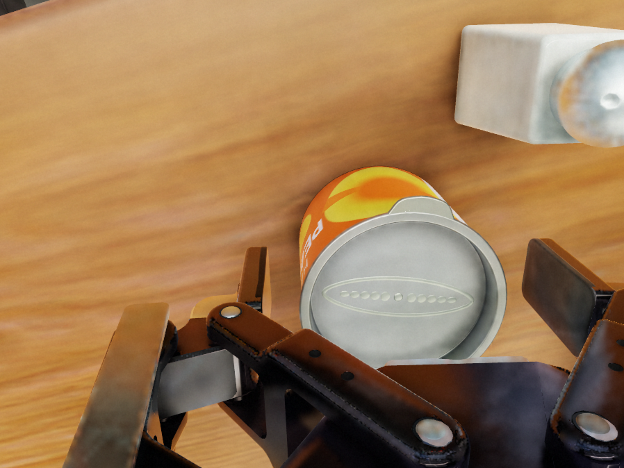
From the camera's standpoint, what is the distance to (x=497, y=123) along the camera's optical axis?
0.511 feet

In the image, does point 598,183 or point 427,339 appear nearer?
point 427,339

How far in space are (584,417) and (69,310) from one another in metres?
0.20

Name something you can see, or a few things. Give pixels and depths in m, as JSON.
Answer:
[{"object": "white block", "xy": [508, 64], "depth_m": 0.146}]

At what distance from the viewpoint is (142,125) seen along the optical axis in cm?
18.8

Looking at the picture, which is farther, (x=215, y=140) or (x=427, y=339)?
(x=215, y=140)

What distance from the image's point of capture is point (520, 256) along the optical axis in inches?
8.50

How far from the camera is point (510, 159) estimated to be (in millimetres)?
199

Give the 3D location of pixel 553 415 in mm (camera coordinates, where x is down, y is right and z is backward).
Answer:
(30, 39, -82)

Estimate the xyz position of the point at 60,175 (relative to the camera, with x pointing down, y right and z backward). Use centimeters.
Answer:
(-2.3, -10.1, -19.4)

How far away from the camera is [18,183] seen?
0.19 m

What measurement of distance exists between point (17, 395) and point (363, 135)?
0.664 feet

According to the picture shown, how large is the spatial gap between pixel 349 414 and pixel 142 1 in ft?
0.52

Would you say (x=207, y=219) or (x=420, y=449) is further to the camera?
(x=207, y=219)

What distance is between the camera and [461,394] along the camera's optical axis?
94 mm

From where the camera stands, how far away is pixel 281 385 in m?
0.10

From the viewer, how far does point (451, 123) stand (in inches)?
7.58

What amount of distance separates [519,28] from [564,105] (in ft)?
0.14
